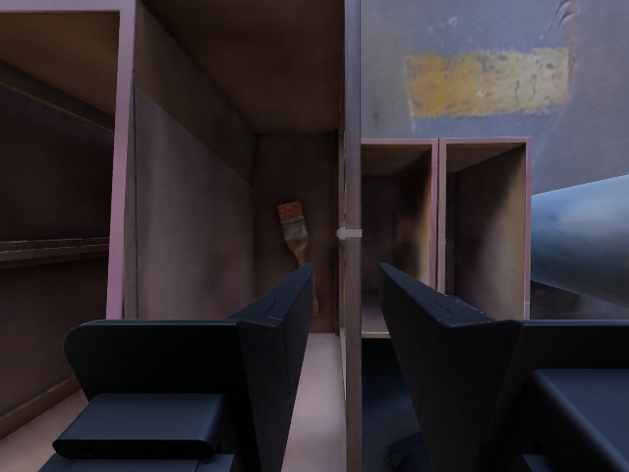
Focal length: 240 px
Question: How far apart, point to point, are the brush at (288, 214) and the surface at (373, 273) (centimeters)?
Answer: 27.5 cm

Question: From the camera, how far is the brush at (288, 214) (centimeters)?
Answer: 30.2 cm

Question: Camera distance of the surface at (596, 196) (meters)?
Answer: 0.434 m

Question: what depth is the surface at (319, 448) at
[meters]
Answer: 0.145 m

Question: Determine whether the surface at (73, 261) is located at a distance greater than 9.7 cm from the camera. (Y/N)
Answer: Y

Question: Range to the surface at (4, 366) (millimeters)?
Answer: 188 mm

